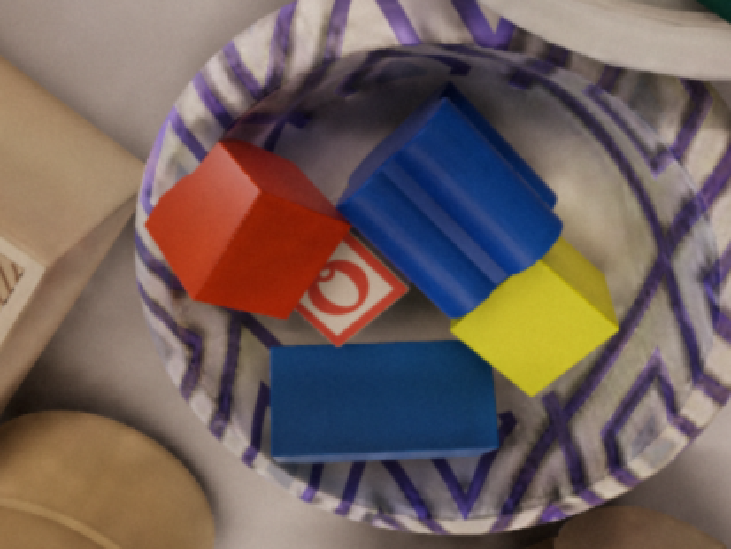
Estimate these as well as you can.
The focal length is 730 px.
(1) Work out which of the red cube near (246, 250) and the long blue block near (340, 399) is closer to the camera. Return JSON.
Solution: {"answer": "red cube"}
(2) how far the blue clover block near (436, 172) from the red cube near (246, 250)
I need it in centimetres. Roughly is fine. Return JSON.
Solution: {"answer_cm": 4}
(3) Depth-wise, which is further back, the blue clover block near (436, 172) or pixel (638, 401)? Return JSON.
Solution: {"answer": "pixel (638, 401)"}
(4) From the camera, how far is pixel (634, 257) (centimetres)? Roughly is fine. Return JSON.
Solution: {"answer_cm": 19}
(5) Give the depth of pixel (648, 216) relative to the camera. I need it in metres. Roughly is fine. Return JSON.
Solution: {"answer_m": 0.18}
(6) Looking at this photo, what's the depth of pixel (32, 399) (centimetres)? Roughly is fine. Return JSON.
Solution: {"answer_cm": 26}
